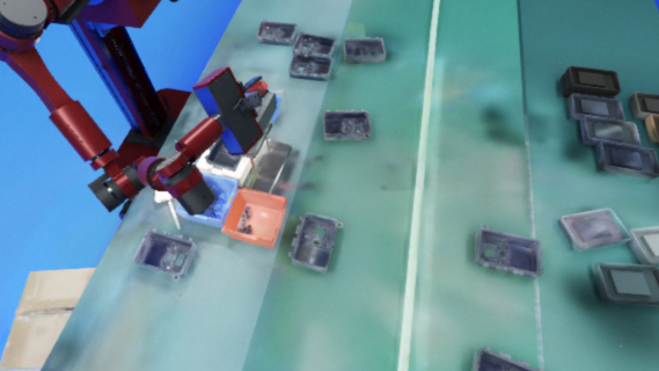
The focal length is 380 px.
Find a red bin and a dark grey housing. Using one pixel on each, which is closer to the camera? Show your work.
Red bin: at (271, 206), depth: about 102.6 cm
Dark grey housing: at (332, 118), depth: about 118.5 cm
Compare the depths: 102.6 < 118.5
Closer: red bin
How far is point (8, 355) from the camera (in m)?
1.27
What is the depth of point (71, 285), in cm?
138.6
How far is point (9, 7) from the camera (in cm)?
68.9
